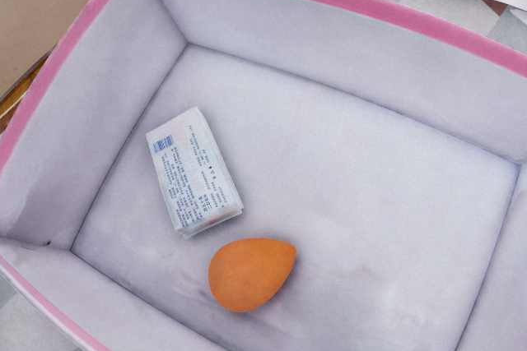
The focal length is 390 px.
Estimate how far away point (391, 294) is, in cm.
23.6
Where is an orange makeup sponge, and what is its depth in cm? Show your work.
Pixel: (236, 268)
Opposite edges: (208, 274), (287, 274)
Size in pixels = 287 - 208 = 79 px
Actual size: about 4.7 cm
Depth = focal length * actual size / size in pixels = 390 * 4.7 / 79 = 23.2 cm
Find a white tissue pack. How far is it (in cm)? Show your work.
Pixel: (187, 140)
Opposite edges: (160, 185), (223, 158)
Size in pixels = sqrt((223 - 160)^2 + (185 - 158)^2) = 69 px
Actual size: about 4.7 cm
Depth = focal length * actual size / size in pixels = 390 * 4.7 / 69 = 26.6 cm
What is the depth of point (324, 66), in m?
0.25
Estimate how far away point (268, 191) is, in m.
0.26
